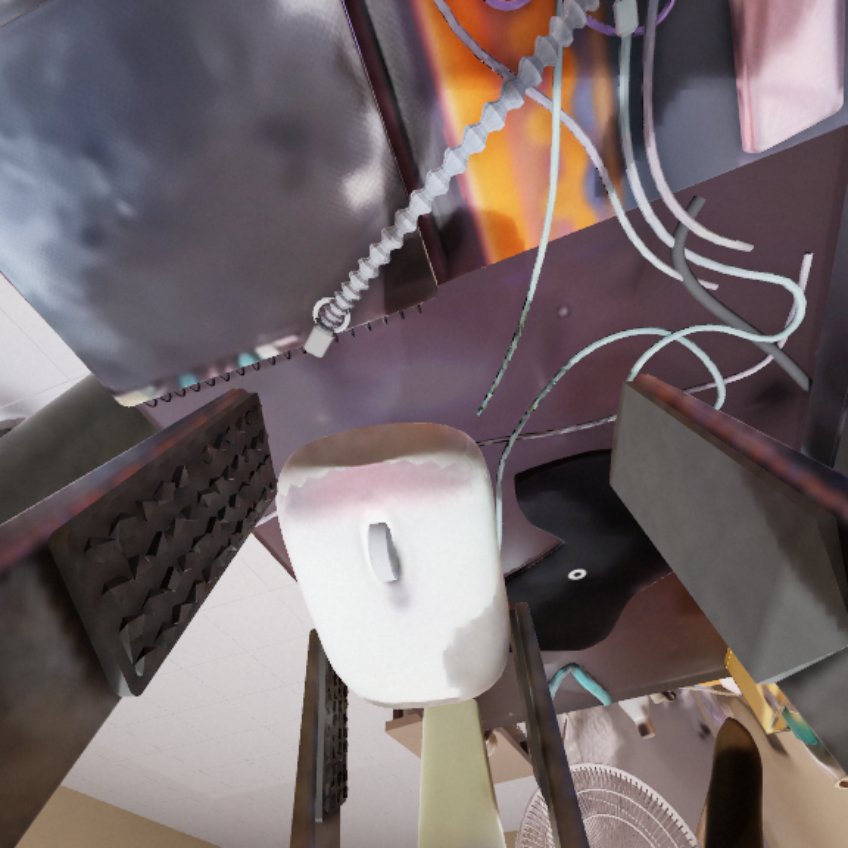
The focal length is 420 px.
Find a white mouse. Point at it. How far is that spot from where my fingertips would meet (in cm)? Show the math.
Where the fingertips would meet: at (440, 438), depth ≈ 9.3 cm
White mouse: at (407, 633), depth ≈ 11.4 cm
Ahead = object depth - fingertip depth = 11.4 - 9.3 = 2.1 cm
Right of the fingertips ≈ -0.9 cm
Down from the fingertips ≈ 5.3 cm
Straight-line distance = √(ahead² + right² + down²) = √(2.1² + (-0.9)² + 5.3²) = 5.8 cm
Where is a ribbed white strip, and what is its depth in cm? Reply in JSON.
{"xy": [477, 131], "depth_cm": 15.3}
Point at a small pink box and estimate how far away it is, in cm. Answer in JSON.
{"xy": [807, 78], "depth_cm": 16.1}
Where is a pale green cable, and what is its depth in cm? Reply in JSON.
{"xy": [698, 349], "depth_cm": 22.5}
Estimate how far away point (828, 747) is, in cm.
4.4
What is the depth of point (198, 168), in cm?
16.6
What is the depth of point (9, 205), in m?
0.17
